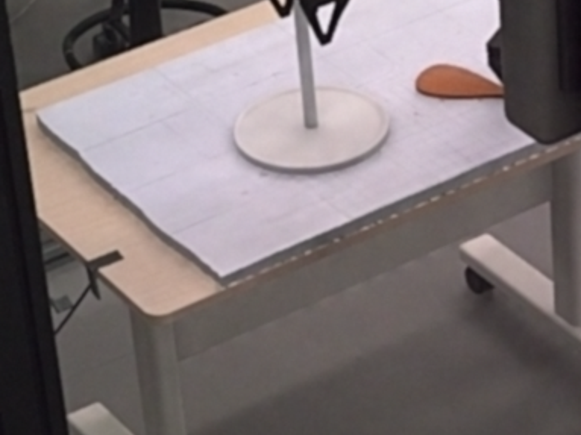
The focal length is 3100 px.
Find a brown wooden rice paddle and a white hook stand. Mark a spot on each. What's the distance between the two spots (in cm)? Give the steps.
Brown wooden rice paddle: pixel (437, 76), depth: about 423.4 cm
White hook stand: pixel (323, 132), depth: about 412.4 cm
Difference in the image plane: about 17.2 cm
Depth difference = 423.4 - 412.4 = 11.0 cm
Straight-line distance = sqrt(difference in the image plane^2 + depth difference^2) = sqrt(17.2^2 + 11.0^2) = 20.4 cm
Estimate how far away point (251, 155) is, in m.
4.085
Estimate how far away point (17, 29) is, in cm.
572.4
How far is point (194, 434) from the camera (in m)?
4.672
